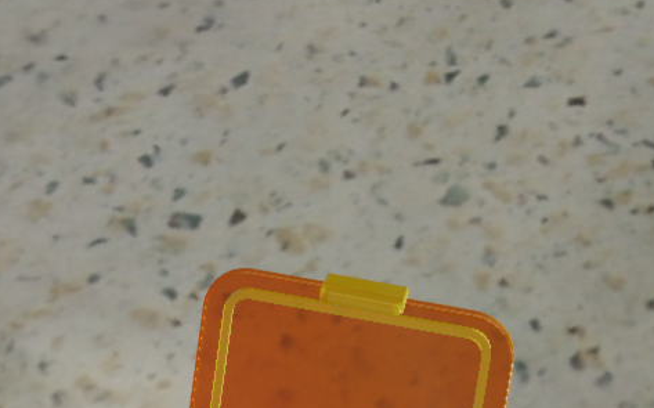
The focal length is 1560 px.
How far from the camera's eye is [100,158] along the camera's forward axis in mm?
236

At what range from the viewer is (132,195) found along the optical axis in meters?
0.232

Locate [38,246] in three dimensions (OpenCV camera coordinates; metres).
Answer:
(-0.042, 0.006, 0.226)

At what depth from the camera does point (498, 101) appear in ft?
0.805

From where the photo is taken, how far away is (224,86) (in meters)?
0.245

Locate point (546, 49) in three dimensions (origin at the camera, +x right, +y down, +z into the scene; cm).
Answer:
(3.5, -2.5, 25.2)

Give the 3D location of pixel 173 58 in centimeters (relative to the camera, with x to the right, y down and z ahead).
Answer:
(-2.4, -2.3, 24.8)

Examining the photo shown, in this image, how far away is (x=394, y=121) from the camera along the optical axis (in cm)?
24.2

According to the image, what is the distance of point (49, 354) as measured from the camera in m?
0.216

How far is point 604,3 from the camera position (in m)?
0.259

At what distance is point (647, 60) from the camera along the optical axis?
0.826 ft

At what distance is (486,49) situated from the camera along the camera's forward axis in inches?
9.91
